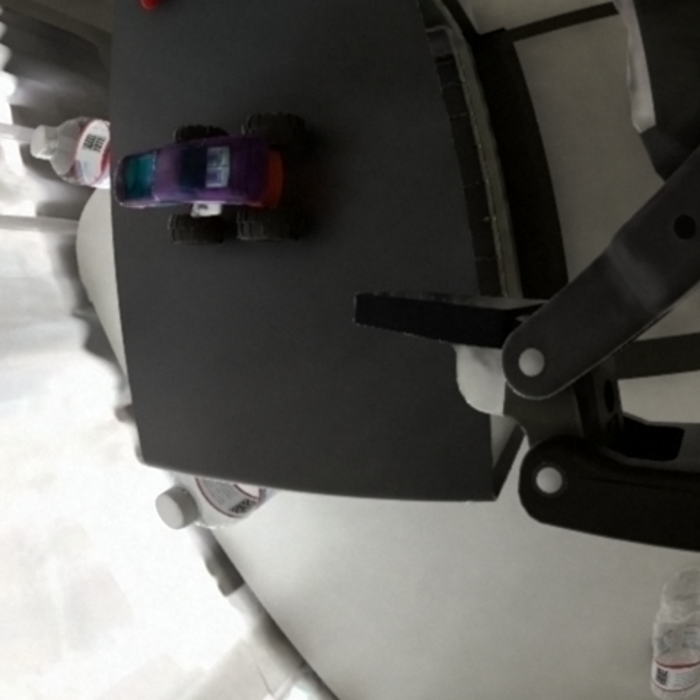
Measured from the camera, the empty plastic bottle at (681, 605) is 27.0 cm away.
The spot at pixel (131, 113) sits 21.1 cm from the camera.
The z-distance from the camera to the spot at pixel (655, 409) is 31.0 cm.
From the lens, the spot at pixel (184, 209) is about 20.4 cm away.
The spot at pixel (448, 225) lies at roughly 15.8 cm from the camera.
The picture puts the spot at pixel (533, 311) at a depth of 7.7 cm.
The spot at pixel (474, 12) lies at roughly 30.3 cm from the camera.
